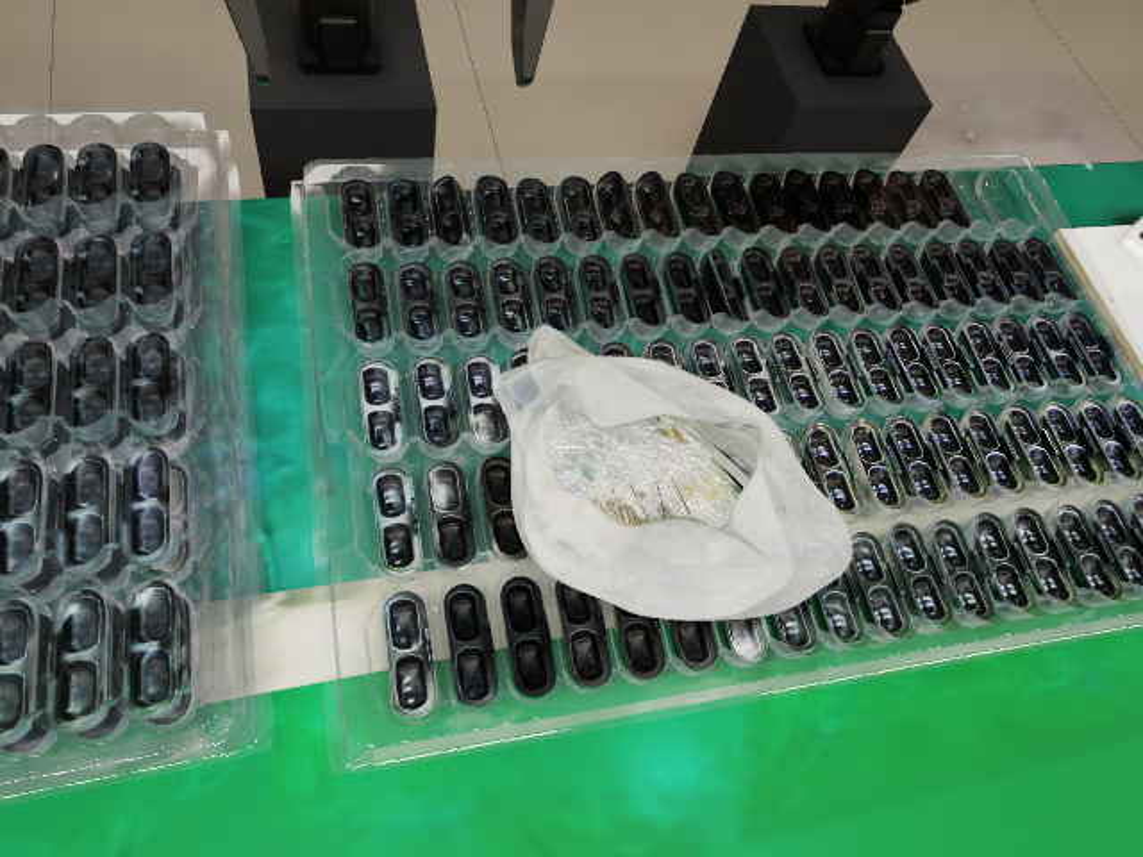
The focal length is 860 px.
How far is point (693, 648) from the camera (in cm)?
48.7
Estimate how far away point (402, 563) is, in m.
0.48
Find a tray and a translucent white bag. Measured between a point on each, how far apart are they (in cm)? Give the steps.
Tray: at (197, 432), depth ~ 45.0 cm
Translucent white bag: at (770, 570), depth ~ 44.2 cm
Difference in the image plane ~ 30.6 cm
Depth difference = 45.0 - 44.2 = 0.8 cm
Distance = sqrt(difference in the image plane**2 + depth difference**2) = sqrt(30.6**2 + 0.8**2) = 30.6 cm
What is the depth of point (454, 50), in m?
1.85
